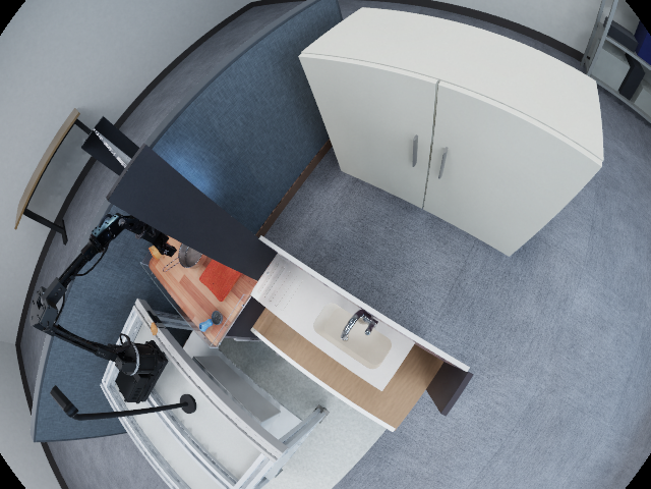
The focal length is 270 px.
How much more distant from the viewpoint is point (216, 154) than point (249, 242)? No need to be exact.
approximately 13 in

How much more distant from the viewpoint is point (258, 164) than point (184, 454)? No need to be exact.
approximately 21 in

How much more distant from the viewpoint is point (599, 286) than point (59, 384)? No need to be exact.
approximately 9 in

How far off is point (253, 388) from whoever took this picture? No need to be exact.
approximately 35 in

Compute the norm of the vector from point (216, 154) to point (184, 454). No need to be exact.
approximately 40 in

